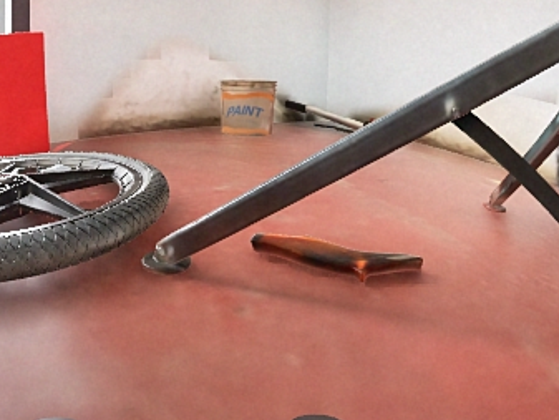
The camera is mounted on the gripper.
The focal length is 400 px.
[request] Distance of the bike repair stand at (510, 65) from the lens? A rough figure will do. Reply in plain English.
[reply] It's about 27 cm away.
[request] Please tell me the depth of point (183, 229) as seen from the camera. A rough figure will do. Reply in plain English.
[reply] The camera is 38 cm from point (183, 229).
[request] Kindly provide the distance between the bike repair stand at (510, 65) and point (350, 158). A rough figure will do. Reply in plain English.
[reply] Just about 16 cm.
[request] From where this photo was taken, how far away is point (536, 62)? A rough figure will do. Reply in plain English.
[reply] Roughly 27 cm.
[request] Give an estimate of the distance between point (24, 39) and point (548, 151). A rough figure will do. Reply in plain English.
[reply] About 110 cm, straight-line.
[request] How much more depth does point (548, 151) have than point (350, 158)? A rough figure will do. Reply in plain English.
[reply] 20 cm behind.
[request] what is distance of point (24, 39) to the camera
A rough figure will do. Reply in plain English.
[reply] Somewhere near 76 cm.
